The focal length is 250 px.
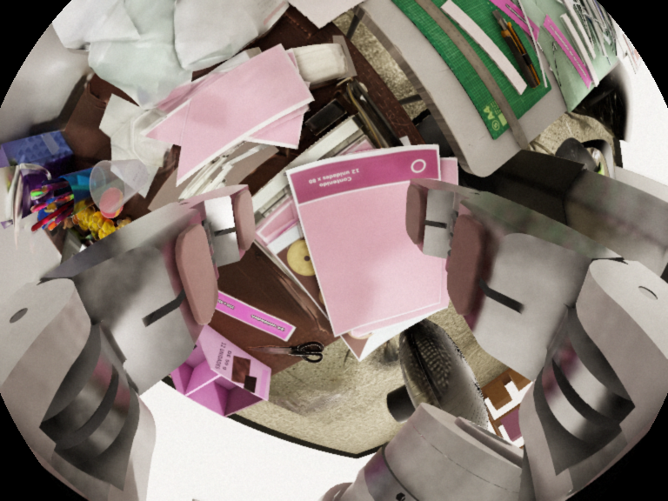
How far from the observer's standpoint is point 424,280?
420mm

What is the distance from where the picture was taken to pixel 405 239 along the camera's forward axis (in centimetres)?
38.0

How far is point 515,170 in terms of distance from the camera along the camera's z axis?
1.777 ft

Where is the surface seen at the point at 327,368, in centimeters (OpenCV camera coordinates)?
(-4.7, 85.6, 168.1)

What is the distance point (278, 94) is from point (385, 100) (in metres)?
0.166

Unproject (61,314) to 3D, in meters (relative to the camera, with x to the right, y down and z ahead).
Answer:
(-0.040, 0.009, 0.020)

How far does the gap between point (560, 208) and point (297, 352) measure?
70.8 centimetres

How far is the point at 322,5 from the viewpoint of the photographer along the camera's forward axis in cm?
23.5

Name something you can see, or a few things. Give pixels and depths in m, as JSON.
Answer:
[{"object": "pink printed sheet", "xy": [370, 195], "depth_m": 0.347}, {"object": "green cutting mat", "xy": [486, 23], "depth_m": 0.244}]

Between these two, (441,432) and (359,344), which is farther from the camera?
(359,344)

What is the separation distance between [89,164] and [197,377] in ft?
1.804

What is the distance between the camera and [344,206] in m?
0.351

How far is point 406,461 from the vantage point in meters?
0.073

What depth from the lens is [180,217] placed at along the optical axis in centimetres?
6.6

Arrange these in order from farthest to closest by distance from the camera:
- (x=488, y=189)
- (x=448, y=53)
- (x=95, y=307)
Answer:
(x=488, y=189) > (x=448, y=53) > (x=95, y=307)

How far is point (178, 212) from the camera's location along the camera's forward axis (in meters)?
0.074

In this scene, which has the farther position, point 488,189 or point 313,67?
point 488,189

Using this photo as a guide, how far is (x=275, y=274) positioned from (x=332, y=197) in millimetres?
197
